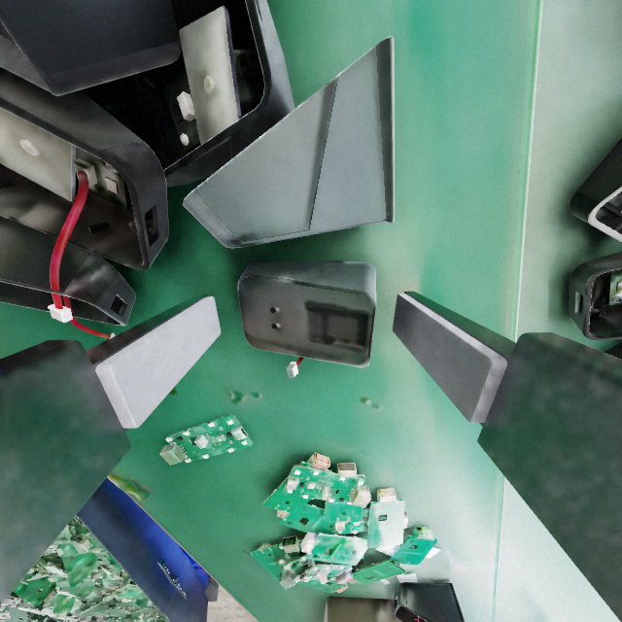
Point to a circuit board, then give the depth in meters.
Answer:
(314, 514), 0.168 meters

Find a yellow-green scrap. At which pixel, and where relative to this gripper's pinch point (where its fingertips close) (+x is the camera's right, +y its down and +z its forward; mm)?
(120, 480), offset (-145, 130, 69)

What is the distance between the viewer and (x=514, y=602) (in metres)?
0.266

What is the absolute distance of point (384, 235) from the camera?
0.096 meters

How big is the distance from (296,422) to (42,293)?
146 mm

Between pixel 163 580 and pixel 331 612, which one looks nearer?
pixel 331 612

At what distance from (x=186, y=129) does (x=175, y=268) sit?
5.7cm

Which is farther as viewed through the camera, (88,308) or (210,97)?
(88,308)

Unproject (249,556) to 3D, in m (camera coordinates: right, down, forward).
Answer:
(-0.062, 0.245, 0.203)

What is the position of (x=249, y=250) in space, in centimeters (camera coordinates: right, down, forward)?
(-3.0, -2.9, 9.8)

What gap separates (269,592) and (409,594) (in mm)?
154

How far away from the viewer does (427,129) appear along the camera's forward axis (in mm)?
82

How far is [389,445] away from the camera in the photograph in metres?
0.148

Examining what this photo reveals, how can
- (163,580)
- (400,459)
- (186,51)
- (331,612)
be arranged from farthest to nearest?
(163,580)
(331,612)
(400,459)
(186,51)

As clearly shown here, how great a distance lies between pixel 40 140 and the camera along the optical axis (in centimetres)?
6.0

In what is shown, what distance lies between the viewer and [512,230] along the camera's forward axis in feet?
0.315

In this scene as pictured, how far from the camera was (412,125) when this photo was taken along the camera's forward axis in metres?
0.082

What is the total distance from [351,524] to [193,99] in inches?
11.22

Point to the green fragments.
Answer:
(67, 599)

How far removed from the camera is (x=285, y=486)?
5.81 inches

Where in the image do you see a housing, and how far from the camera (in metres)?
(347, 185), 0.059 metres
